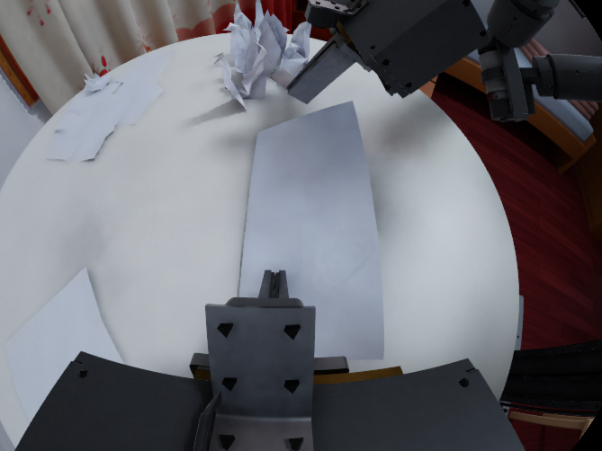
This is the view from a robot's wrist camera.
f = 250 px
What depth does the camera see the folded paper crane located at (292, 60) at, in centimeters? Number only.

27.3

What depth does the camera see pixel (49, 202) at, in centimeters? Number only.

21.0

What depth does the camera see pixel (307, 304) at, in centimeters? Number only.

15.7

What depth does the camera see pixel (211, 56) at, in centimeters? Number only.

33.3

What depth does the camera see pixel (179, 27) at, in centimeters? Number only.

71.6

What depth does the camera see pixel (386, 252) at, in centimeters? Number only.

20.7

